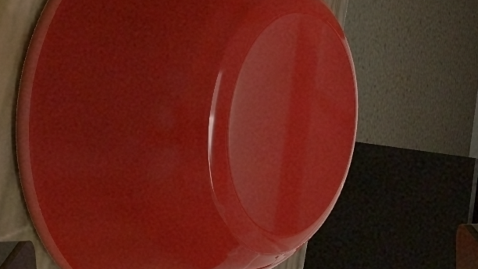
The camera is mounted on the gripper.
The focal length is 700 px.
The gripper is lined up with the red bowl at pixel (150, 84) once it moves 29 millimeters to the left and 24 millimeters up.
Seen from the hand camera, aiming at the spot at pixel (176, 77) calls for a shift up.
In the gripper's forward direction, the gap from the tips to the red bowl measures 76 millimeters.
Compared with the fingertips, the spot at pixel (176, 77) sits off to the side by 21 millimeters to the left.
For the fingertips to be even with the spot at pixel (176, 77), the arm must advance 76 millimeters.
